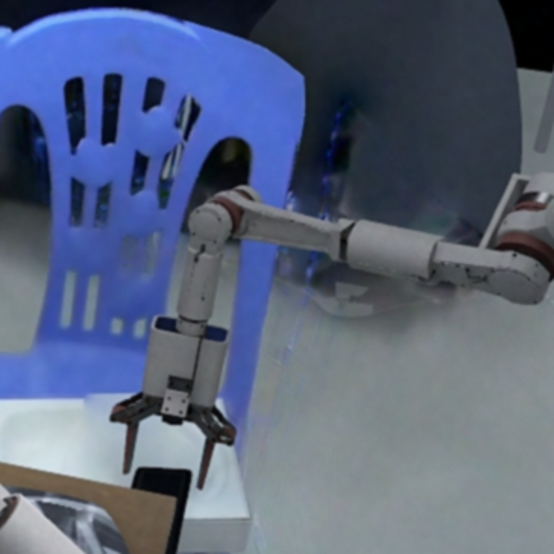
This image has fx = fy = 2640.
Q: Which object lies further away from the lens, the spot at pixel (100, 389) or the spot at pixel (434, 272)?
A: The spot at pixel (100, 389).
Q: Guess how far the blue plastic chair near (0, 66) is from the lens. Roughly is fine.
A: Around 3.0 m.
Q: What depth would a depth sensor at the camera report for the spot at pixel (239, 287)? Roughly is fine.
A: Around 3.2 m.
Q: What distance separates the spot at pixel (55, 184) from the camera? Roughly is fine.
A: Around 3.1 m.
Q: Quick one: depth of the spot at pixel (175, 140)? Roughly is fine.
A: Around 3.1 m.
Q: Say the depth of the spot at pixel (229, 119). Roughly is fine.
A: Around 3.1 m.
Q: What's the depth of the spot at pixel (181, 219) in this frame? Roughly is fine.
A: Around 3.2 m.
